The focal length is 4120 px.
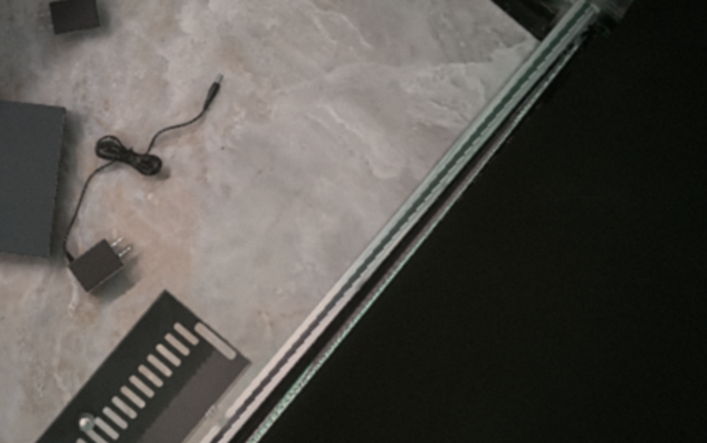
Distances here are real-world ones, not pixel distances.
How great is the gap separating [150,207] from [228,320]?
143 millimetres

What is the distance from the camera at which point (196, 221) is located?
14.112 feet

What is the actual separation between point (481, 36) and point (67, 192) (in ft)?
1.52

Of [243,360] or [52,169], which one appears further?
[52,169]

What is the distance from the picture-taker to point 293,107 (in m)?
4.30

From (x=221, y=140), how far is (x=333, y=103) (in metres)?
0.12

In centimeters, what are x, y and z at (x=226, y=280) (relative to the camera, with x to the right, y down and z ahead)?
(-13.2, 6.2, 429.9)

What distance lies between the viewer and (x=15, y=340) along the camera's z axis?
4.30 metres

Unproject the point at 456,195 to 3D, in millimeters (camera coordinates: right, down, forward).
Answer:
(106, -27, 4233)

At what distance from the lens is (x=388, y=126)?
14.120ft

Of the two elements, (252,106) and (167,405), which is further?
(252,106)

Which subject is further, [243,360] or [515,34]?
[515,34]

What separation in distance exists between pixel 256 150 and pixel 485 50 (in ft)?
0.86

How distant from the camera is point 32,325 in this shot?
169.22 inches

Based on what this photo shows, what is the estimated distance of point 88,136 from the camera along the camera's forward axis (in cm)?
430.5

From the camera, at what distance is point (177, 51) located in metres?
4.31

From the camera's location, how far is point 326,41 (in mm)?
4308

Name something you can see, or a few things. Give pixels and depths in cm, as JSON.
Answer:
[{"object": "black power adapter", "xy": [100, 258], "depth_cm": 427.5}, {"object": "dark grey box", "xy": [0, 157], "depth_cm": 427.8}]
